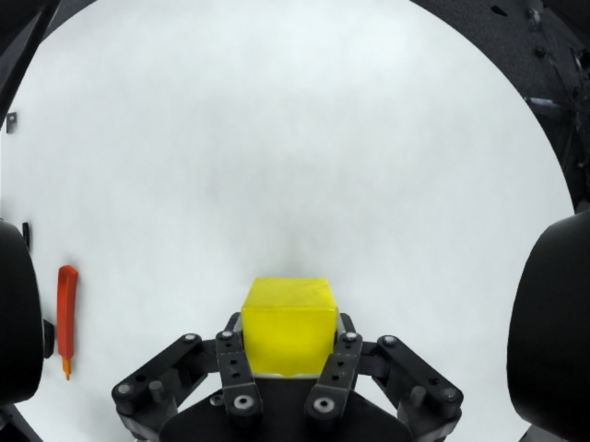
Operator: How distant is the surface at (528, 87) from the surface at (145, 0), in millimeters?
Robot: Approx. 1480 mm
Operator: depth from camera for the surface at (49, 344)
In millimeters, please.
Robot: Approx. 202 mm
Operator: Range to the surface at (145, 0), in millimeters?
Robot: Approx. 173 mm
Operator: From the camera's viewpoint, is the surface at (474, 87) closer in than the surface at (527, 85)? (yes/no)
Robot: Yes
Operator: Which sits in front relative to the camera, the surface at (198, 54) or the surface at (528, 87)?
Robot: The surface at (198, 54)
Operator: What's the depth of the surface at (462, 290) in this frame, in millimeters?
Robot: Approx. 206 mm
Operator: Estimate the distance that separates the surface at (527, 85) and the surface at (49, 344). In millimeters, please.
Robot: Approx. 1741 mm
